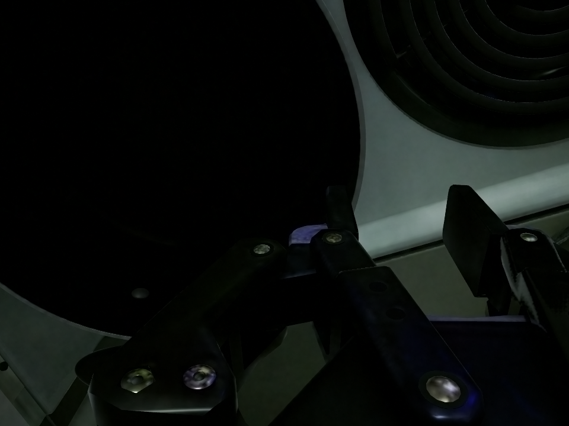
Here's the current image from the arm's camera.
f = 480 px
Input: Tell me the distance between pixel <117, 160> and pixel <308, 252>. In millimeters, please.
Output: Close to 249 millimetres.
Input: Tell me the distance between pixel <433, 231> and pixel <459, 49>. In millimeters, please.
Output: Close to 131 millimetres.
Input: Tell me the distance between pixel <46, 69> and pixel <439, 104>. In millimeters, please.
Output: Close to 264 millimetres.
